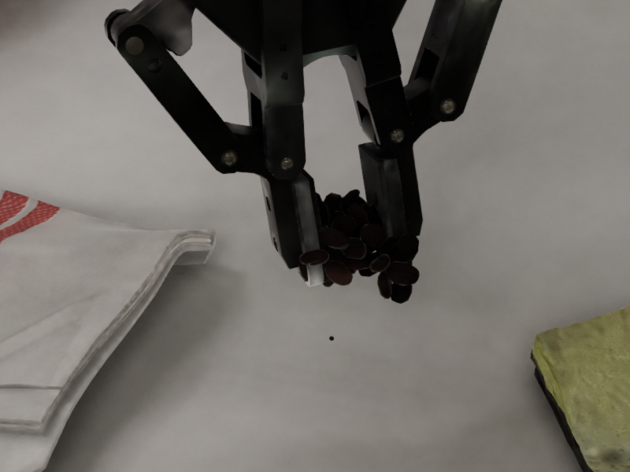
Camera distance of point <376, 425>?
72.1 cm
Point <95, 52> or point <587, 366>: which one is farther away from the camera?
point <95, 52>
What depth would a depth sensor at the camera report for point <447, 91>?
64.9 cm
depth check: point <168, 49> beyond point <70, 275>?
no
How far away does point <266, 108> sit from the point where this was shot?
63.4 cm
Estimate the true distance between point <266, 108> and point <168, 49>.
3.6 cm
